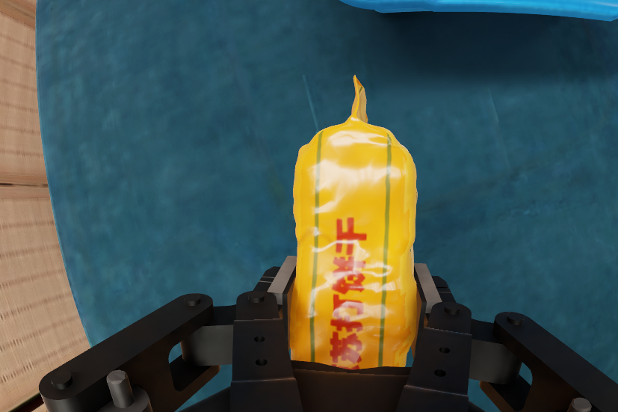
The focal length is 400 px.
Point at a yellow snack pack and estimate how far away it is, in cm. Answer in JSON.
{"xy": [340, 284], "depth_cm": 12.3}
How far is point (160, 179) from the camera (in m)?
0.316
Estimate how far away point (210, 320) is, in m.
0.107
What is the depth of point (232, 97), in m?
0.312
